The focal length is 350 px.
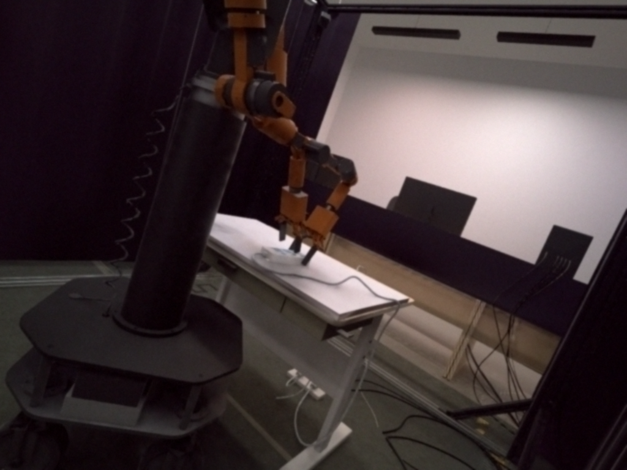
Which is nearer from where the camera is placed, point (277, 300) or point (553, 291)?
point (277, 300)

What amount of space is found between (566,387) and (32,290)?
2.408 metres

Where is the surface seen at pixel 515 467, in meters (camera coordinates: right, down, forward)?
(0.912, 1.050, 1.568)

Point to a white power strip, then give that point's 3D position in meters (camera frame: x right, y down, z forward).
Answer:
(280, 257), at (-0.099, 0.068, 1.027)

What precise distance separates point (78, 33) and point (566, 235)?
275.6 cm

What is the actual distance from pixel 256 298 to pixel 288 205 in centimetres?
59.0

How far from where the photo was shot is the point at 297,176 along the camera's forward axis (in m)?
0.972

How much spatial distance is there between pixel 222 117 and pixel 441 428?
1.721m

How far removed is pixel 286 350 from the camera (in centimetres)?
135.8

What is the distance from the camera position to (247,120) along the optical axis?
2.598 meters

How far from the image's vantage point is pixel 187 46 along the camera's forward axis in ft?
6.483

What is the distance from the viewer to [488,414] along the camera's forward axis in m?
1.682

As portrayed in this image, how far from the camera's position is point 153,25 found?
5.958ft

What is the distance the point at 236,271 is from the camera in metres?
1.016

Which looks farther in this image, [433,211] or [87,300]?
[433,211]

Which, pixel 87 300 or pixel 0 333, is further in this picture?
pixel 0 333

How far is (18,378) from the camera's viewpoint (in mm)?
784

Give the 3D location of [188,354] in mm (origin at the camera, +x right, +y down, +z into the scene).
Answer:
(-309, 296, 857)
